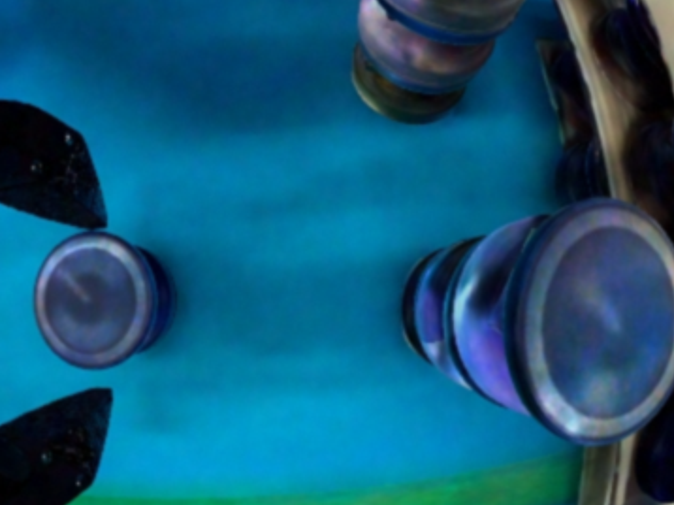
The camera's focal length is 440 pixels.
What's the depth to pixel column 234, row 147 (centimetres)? About 21.8 cm
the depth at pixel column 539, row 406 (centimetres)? About 9.0 cm
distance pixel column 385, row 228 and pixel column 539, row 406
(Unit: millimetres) About 139 mm
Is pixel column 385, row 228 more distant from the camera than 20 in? No
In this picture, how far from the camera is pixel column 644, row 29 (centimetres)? About 14.6 cm
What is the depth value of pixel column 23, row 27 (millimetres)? About 218 mm
